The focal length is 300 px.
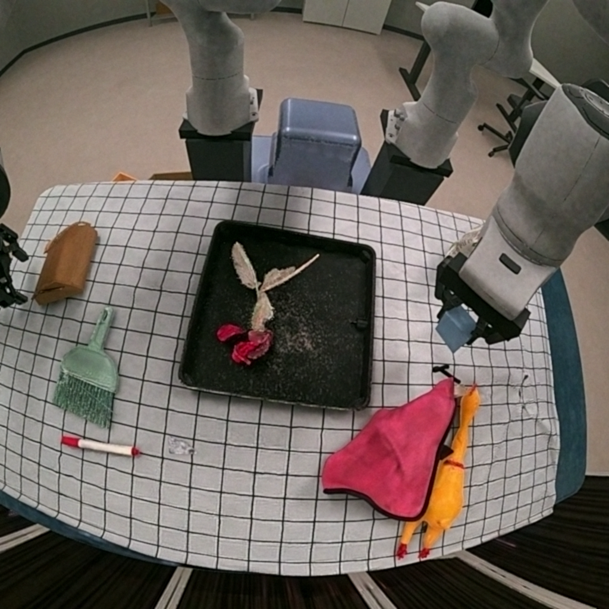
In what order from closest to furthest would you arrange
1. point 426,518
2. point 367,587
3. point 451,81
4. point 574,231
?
point 574,231, point 426,518, point 451,81, point 367,587

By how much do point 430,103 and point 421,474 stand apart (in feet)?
2.32

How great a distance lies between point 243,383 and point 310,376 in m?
0.10

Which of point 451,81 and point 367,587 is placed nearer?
point 451,81

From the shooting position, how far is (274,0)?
1.008 feet

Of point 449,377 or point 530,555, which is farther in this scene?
point 530,555

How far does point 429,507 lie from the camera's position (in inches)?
14.69

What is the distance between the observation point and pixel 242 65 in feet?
1.54

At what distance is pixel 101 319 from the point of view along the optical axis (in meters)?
0.43

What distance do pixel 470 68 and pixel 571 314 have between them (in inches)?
26.19

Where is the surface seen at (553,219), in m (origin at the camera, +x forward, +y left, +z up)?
(0.171, -0.189, 0.064)

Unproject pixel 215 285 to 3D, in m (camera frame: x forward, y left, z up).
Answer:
(0.485, 0.146, 0.032)

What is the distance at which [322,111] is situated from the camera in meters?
0.66

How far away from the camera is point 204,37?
0.38 m

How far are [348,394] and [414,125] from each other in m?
0.59

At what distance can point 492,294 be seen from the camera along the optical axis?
0.21 meters

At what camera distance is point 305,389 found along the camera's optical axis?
449 mm
